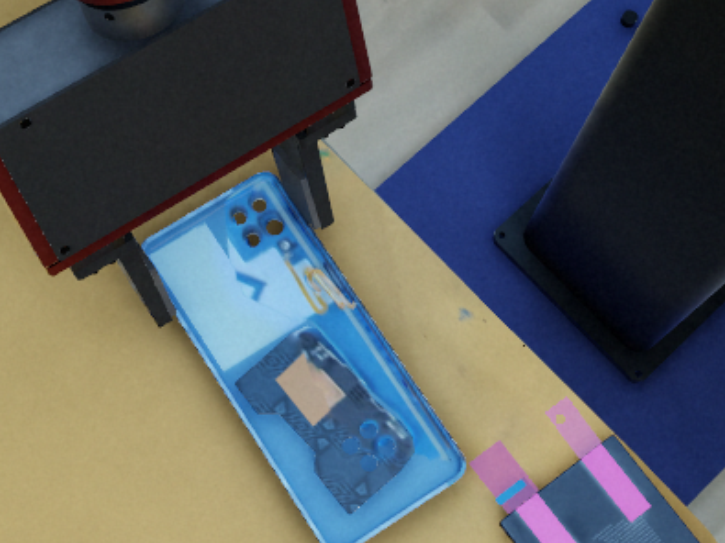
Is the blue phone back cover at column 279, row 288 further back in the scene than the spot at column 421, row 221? No.
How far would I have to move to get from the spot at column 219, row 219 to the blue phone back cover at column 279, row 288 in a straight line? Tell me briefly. Somewhere around 4 centimetres.
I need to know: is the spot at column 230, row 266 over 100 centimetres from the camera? No.
